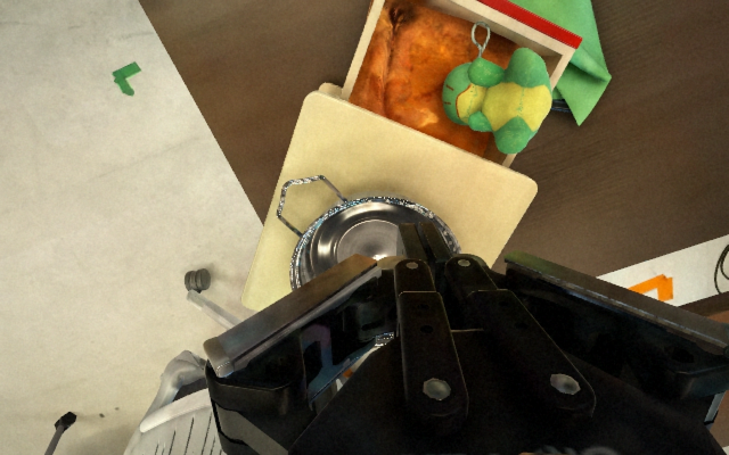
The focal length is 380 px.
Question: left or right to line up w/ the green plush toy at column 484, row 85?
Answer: Going by the photo, right.

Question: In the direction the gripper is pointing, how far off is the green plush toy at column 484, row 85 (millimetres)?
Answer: 65 millimetres forward.

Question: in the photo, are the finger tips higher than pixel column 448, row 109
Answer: Nope.

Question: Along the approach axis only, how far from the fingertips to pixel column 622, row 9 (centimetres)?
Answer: Still 16.7 centimetres.

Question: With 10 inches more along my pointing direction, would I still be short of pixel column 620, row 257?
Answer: Nope

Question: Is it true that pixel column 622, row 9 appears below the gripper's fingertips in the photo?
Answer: Nope.

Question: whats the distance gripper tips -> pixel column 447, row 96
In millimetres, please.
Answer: approx 104 millimetres

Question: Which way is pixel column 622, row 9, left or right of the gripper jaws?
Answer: For pixel column 622, row 9, it's right.

